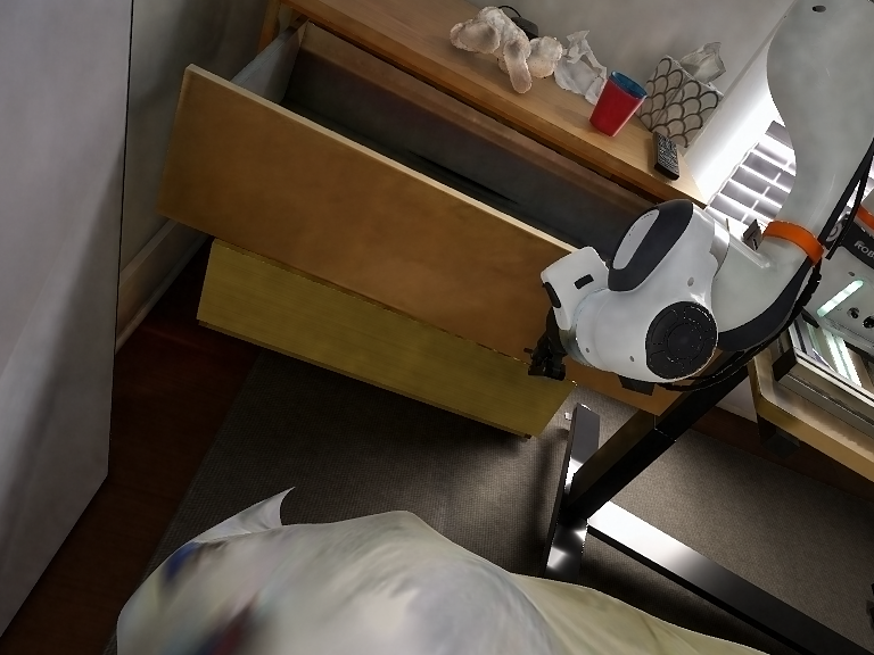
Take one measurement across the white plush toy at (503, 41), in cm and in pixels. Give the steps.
Physical size ≈ 16.0 cm
Edge pixels: (473, 19), (549, 75)
Apparent size = √((549 - 473)² + (75 - 19)²) = 94 px
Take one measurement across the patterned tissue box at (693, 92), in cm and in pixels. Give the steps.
Physical size ≈ 15.3 cm
Edge pixels: (656, 68), (716, 107)
Apparent size = √((716 - 656)² + (107 - 68)²) = 72 px
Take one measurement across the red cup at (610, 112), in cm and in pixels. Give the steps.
Physical size ≈ 8.1 cm
Edge pixels: (599, 130), (624, 91)
Apparent size = √((624 - 599)² + (130 - 91)²) = 46 px
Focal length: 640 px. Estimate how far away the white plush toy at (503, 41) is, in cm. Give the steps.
Distance = focal length · physical size / apparent size = 640 · 16.0 / 94 = 108.9 cm
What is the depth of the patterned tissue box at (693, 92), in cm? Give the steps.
Distance = focal length · physical size / apparent size = 640 · 15.3 / 72 = 136.0 cm
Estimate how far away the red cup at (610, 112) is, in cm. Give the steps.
Distance = focal length · physical size / apparent size = 640 · 8.1 / 46 = 112.7 cm
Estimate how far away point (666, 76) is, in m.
1.344
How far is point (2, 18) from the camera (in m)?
0.460
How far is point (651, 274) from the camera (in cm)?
58.5
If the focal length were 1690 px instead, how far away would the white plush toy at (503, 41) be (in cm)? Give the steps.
Distance = focal length · physical size / apparent size = 1690 · 16.0 / 94 = 287.7 cm
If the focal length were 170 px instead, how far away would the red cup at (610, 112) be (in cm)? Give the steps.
Distance = focal length · physical size / apparent size = 170 · 8.1 / 46 = 29.9 cm
